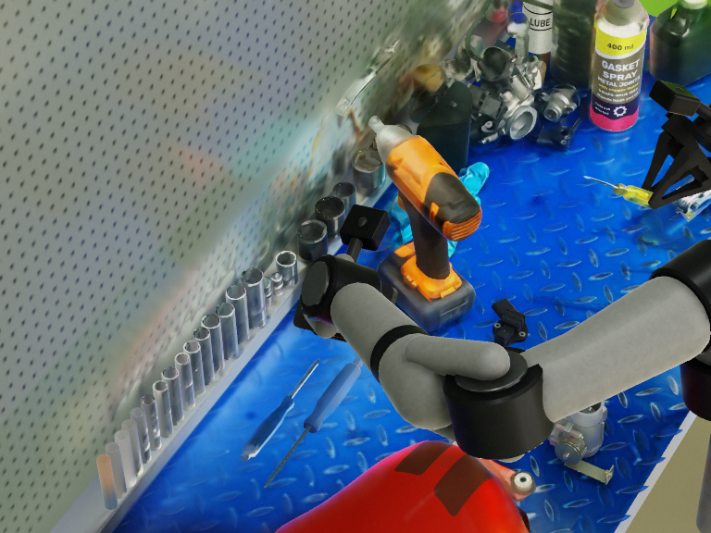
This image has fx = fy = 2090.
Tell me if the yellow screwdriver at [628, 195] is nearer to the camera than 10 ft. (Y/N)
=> Y
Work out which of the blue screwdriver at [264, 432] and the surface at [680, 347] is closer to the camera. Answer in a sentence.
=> Of the blue screwdriver at [264, 432] and the surface at [680, 347], the shallower in depth is the surface at [680, 347].
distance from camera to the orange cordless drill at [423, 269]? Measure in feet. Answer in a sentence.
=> The depth at the orange cordless drill at [423, 269] is 7.9 ft.
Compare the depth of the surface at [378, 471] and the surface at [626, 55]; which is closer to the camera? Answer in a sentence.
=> Of the surface at [626, 55] and the surface at [378, 471], the one nearer the lens is the surface at [378, 471].
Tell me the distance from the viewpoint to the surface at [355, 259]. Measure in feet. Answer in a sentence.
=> Seen from the camera, the surface at [355, 259] lies at a depth of 7.2 ft.
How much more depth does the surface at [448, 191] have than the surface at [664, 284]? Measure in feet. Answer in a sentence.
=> The depth of the surface at [448, 191] exceeds that of the surface at [664, 284] by 1.5 ft.
